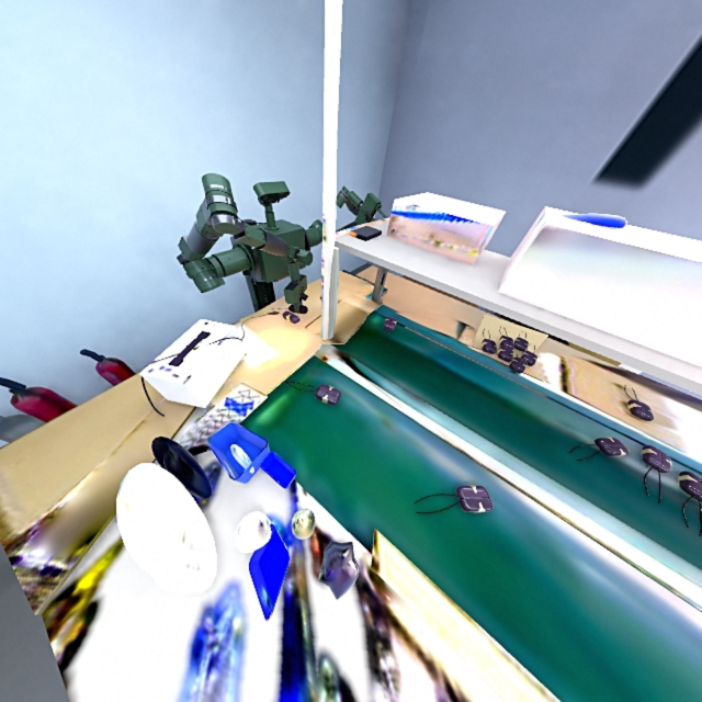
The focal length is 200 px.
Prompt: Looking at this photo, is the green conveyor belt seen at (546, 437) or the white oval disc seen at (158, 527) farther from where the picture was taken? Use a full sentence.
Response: Of the green conveyor belt seen at (546, 437) and the white oval disc seen at (158, 527), the more distant from the viewpoint is the green conveyor belt.

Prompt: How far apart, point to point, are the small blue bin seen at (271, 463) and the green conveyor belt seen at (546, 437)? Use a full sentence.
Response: The segment joining the small blue bin seen at (271, 463) and the green conveyor belt seen at (546, 437) has a length of 106.8 centimetres.

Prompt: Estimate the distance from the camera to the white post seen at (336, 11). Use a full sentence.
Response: Relative to the camera, the white post seen at (336, 11) sits at a depth of 38.0 centimetres.

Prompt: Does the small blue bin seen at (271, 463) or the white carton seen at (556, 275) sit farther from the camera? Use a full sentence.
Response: Of the pair the small blue bin seen at (271, 463) and the white carton seen at (556, 275), the one farther out is the small blue bin.

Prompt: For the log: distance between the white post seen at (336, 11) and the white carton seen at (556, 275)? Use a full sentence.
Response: The actual distance between the white post seen at (336, 11) and the white carton seen at (556, 275) is close to 69.6 centimetres.

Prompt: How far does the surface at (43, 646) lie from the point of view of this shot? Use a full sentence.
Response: From the viewpoint of this photo, the surface at (43, 646) is 80.9 centimetres away.

